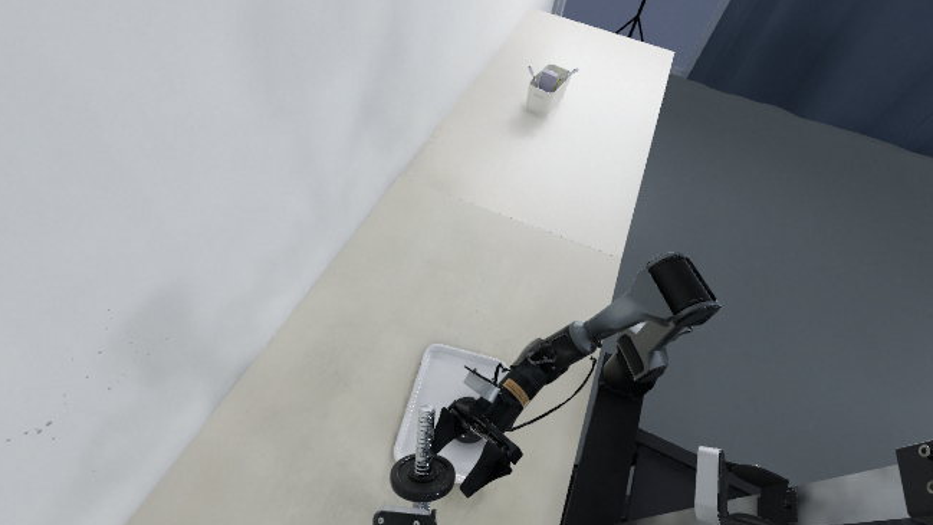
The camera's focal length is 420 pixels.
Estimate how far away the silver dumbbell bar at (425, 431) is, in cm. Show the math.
Actual size ≈ 10.2 cm
Opposite edges: (422, 477), (427, 404)
Size in the image = sqrt((427 - 422)^2 + (477 - 404)^2) = 73 px
Distance = focal length * actual size / size in the image = 420 * 10.2 / 73 = 58.7 cm
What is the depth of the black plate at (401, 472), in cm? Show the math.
Actual size ≈ 9.3 cm
Opposite edges: (389, 477), (455, 477)
Size in the image = 455 - 389 = 66 px
Distance = focal length * actual size / size in the image = 420 * 9.3 / 66 = 59.2 cm
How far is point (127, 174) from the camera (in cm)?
50.8
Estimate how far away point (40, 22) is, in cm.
38.2
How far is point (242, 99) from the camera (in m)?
0.630
